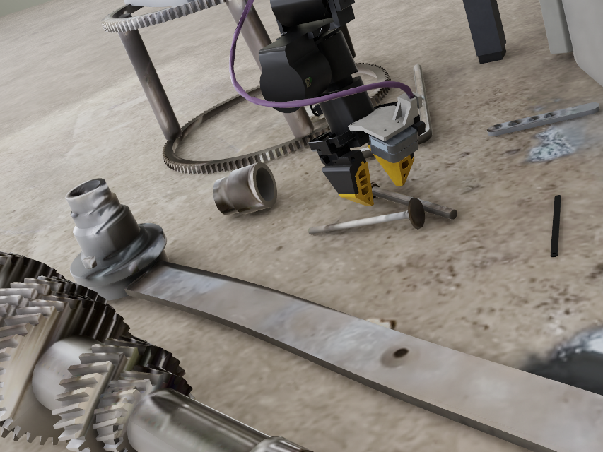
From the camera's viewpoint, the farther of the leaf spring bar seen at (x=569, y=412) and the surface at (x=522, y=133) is the surface at (x=522, y=133).
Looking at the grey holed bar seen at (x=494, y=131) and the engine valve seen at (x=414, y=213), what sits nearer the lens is the engine valve.
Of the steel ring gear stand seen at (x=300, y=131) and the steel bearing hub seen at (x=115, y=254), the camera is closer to the steel bearing hub.
